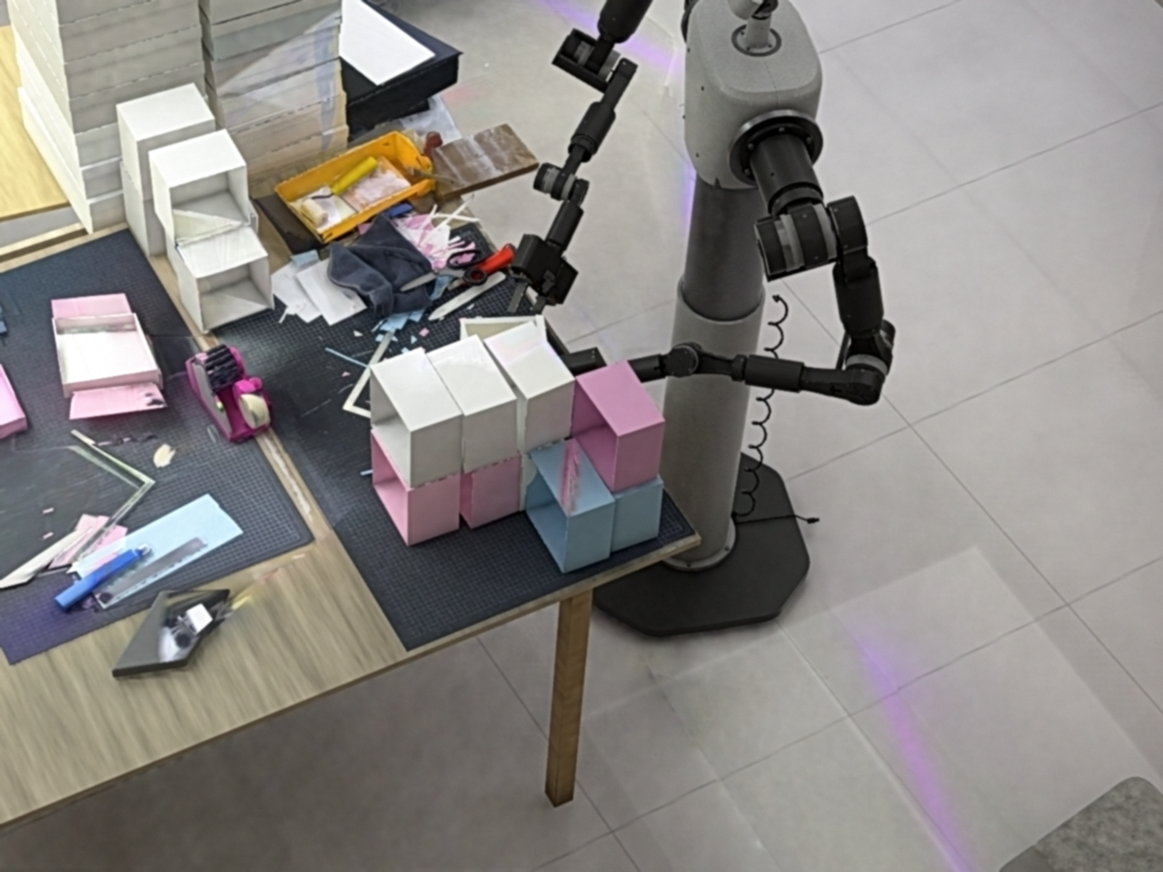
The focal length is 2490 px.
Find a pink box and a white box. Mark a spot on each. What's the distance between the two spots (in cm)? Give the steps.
Pink box: at (633, 422), depth ~ 439.3 cm
White box: at (193, 202), depth ~ 491.4 cm
Gap in the image plane ~ 96.2 cm
Depth gap = 491.4 - 439.3 = 52.1 cm
Distance = sqrt(gap in the image plane**2 + depth gap**2) = sqrt(96.2**2 + 52.1**2) = 109.4 cm
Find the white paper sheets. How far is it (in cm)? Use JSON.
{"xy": [310, 278], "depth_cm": 500.4}
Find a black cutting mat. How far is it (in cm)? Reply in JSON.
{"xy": [442, 579], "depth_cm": 455.0}
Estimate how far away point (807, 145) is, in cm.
448.6
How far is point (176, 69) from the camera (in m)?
4.926
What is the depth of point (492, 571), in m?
4.568
